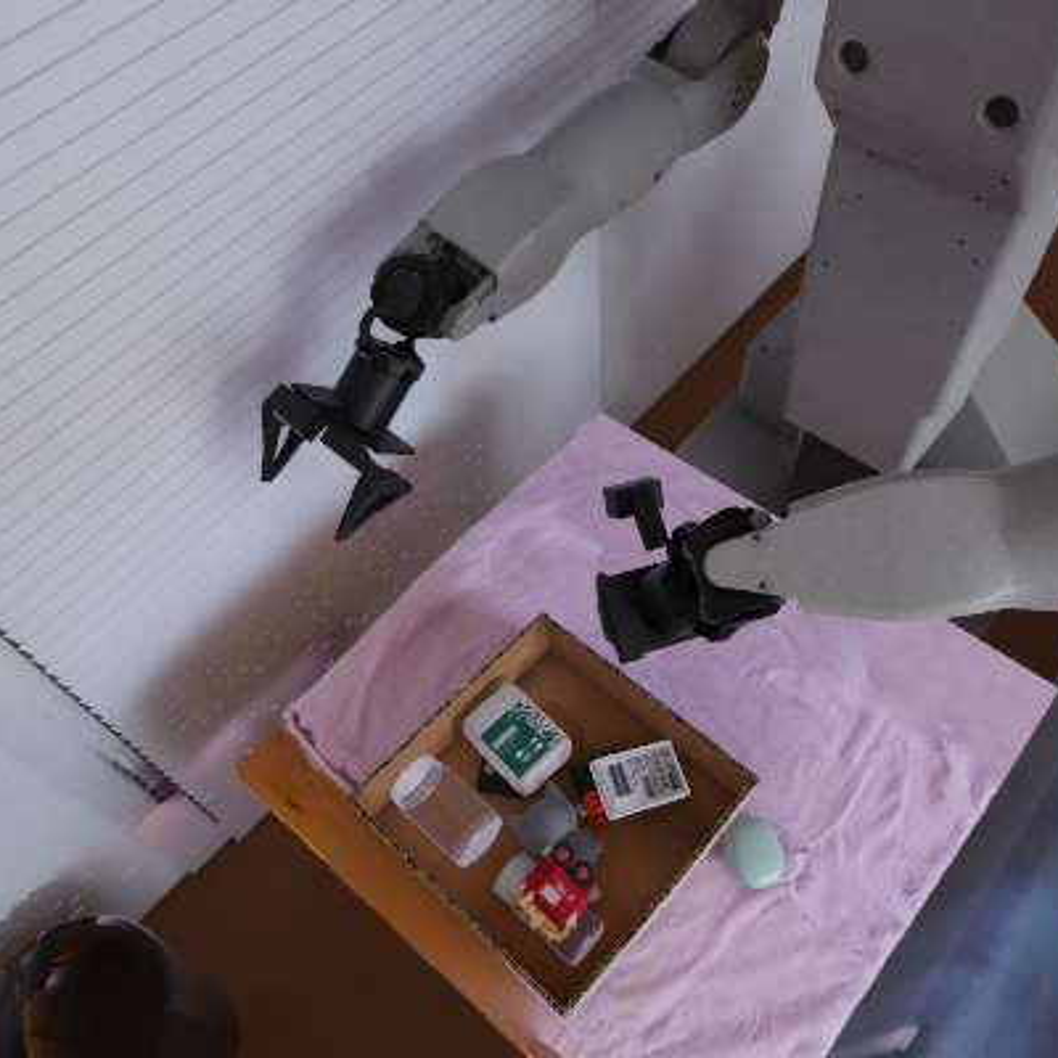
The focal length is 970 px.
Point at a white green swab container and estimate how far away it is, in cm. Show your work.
Position in the image: (514, 744)
Endpoints: (497, 718), (552, 773)
Apparent span = √((552 - 497)² + (773 - 718)²) = 78 px
Actual span ≈ 7.0 cm
Distance from the camera = focal length · actual span / apparent span = 970 · 7.0 / 78 = 87.1 cm
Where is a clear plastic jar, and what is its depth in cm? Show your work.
Position in the image: (437, 805)
Endpoints: (402, 770), (486, 846)
Apparent span = √((486 - 402)² + (846 - 770)²) = 113 px
Actual span ≈ 9.9 cm
Distance from the camera = focal length · actual span / apparent span = 970 · 9.9 / 113 = 85.0 cm
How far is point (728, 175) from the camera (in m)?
1.566
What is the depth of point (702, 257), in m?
1.654
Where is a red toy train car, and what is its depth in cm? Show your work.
Position in the image: (548, 879)
Endpoints: (536, 907), (584, 860)
Apparent span = √((584 - 536)² + (907 - 860)²) = 67 px
Actual span ≈ 5.2 cm
Distance from the camera = focal length · actual span / apparent span = 970 · 5.2 / 67 = 75.3 cm
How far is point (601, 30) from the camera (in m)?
1.113
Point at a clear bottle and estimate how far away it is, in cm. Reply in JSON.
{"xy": [572, 945], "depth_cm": 78.0}
